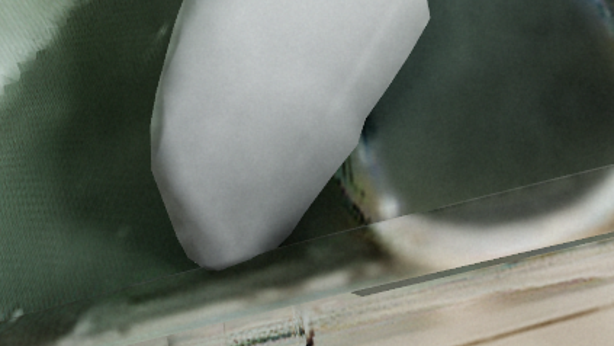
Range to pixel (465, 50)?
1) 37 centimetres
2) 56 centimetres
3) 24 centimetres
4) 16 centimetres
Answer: 3)
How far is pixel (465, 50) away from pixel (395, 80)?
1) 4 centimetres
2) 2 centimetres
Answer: 2)
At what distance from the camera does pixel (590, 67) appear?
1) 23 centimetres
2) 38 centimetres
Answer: 1)
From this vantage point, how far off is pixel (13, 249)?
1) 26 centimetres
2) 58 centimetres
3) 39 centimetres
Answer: 1)
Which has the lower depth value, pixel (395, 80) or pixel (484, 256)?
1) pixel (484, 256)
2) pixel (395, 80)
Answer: 1)
